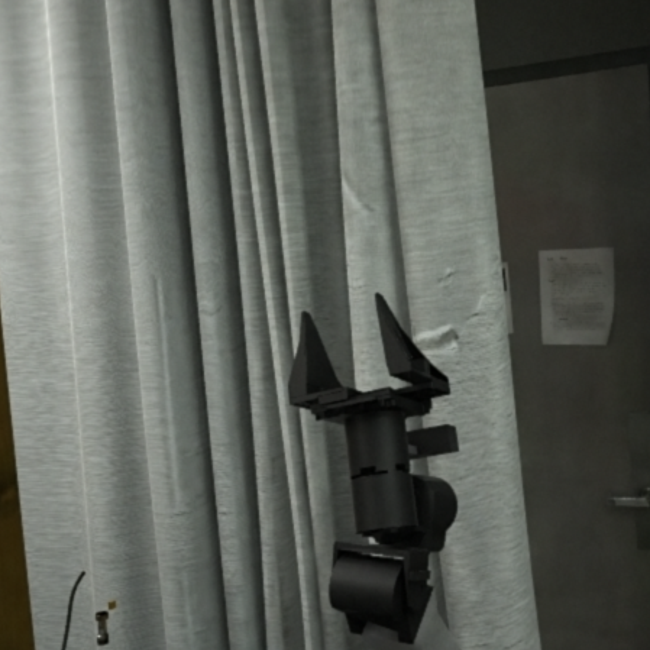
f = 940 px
Operator: closer to camera: pixel <629, 407> or pixel <220, 51>?
Robot: pixel <220, 51>
Operator: Can you estimate how far pixel <28, 10> is from pixel <629, 407>, in m? Just the number.
Robot: 1.90
Operator: need distance pixel <271, 243> to pixel <12, 7>
Answer in m. Just the number.
Robot: 0.60
Operator: Camera-to-pixel <271, 243> range, in m? Just the number.
Robot: 1.23
